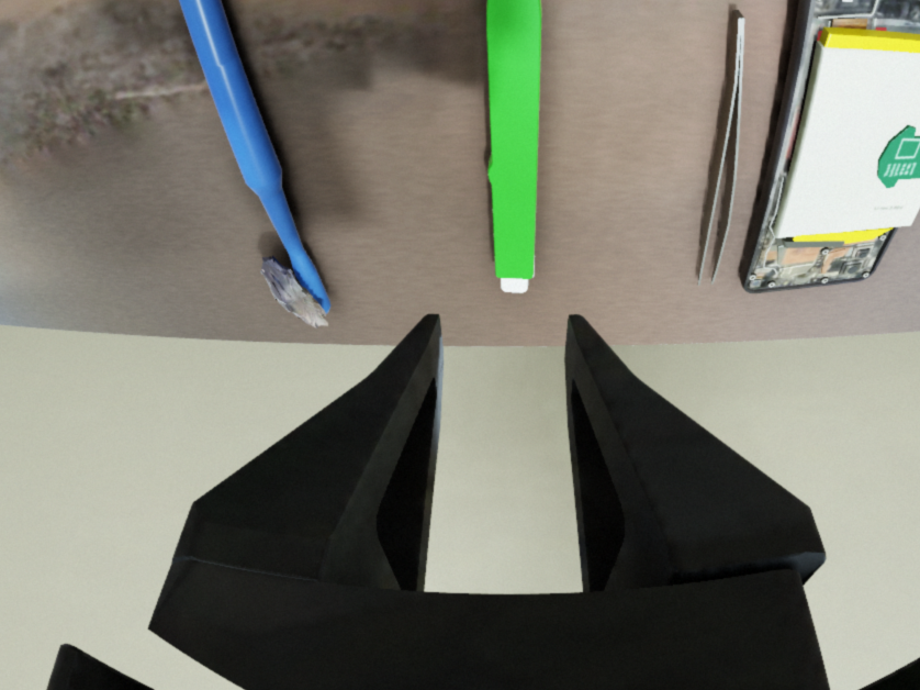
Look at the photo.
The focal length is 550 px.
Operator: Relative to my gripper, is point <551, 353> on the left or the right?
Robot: right
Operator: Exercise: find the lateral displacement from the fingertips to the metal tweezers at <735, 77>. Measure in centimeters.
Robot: 7.3 centimeters to the right
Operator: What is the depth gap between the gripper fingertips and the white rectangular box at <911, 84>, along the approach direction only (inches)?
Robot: 2.3 inches
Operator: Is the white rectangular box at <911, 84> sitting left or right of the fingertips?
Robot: right
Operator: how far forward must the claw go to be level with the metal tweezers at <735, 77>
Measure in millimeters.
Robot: 71 millimeters
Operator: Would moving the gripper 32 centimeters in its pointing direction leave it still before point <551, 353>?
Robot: no
